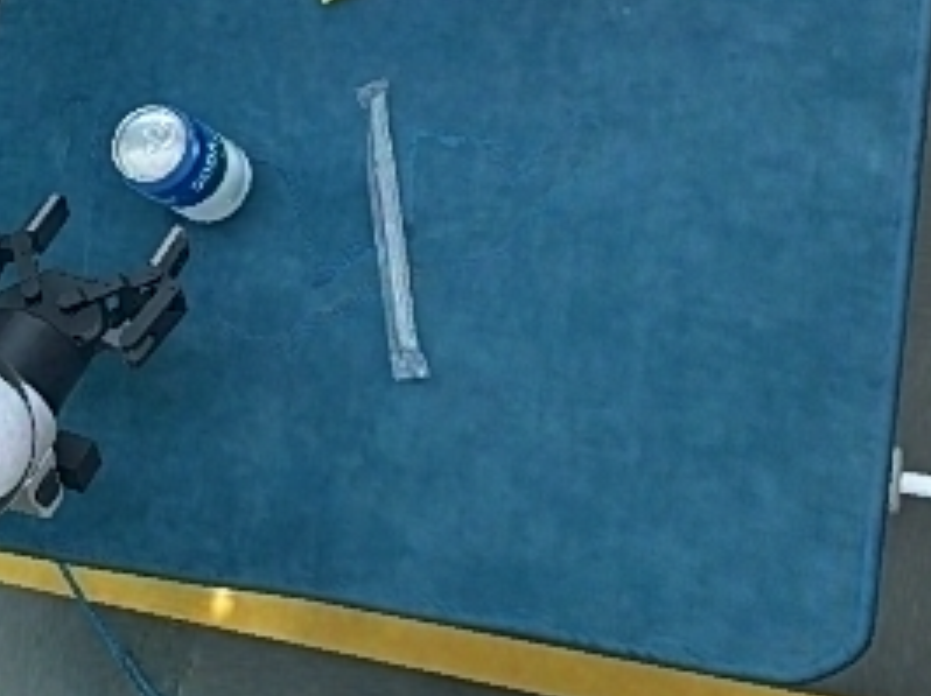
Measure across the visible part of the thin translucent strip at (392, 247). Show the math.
Real span ≈ 21.7 cm
Edge pixels: (369, 84), (411, 377)
Span in the image = √((411 − 369)² + (377 − 84)²) = 296 px
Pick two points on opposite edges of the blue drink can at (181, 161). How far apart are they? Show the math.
Real span ≈ 6.3 cm
Edge pixels: (160, 202), (202, 122)
Span in the image = √((202 − 160)² + (202 − 122)²) = 90 px
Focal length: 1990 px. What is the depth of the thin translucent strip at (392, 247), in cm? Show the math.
Distance from the camera = focal length × real span / span in the image = 1990 × 21.7 / 296 = 145.9 cm
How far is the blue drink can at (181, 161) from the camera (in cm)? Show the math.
Distance from the camera = focal length × real span / span in the image = 1990 × 6.3 / 90 = 139.3 cm
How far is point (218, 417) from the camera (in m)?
1.407
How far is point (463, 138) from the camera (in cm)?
142.5
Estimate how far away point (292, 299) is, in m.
1.420
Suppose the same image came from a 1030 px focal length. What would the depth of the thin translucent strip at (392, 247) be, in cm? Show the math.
Distance from the camera = focal length × real span / span in the image = 1030 × 21.7 / 296 = 75.5 cm
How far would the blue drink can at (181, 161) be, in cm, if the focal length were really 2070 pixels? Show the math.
Distance from the camera = focal length × real span / span in the image = 2070 × 6.3 / 90 = 144.9 cm
